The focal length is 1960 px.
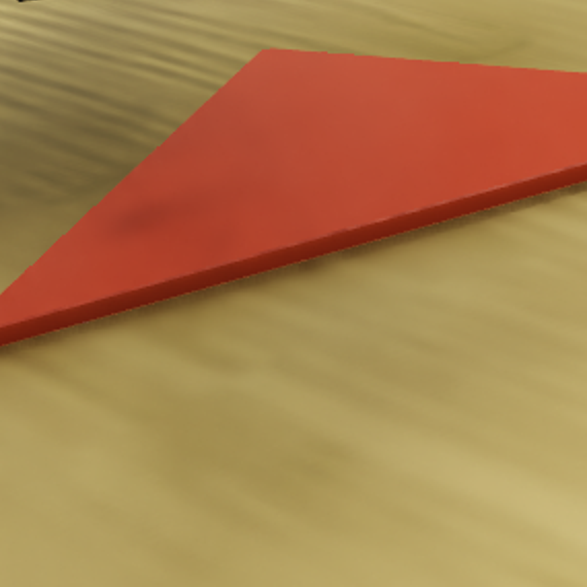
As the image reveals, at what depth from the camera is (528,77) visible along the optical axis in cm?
27.0

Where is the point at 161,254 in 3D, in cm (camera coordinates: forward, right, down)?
(23.7, -1.6, -0.5)

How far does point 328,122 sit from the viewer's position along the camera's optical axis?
26.4 cm

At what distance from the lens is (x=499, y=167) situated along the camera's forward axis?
0.247 m

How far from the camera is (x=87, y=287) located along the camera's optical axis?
9.14 inches

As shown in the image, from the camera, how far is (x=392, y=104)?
0.267 m

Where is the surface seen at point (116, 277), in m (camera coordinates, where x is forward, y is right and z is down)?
(0.234, -0.021, -0.002)

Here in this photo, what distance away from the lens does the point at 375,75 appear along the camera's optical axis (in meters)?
0.276

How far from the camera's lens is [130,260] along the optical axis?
0.777 ft

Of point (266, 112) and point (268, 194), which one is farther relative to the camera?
point (266, 112)

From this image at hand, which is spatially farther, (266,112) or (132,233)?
(266,112)

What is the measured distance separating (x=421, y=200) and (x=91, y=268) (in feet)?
0.135

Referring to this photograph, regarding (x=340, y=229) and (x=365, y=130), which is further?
(x=365, y=130)

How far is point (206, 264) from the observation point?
0.767 ft

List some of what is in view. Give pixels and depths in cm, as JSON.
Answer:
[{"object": "red large triangle", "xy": [458, 145], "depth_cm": 25.4}]

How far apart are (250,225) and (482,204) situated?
29 millimetres
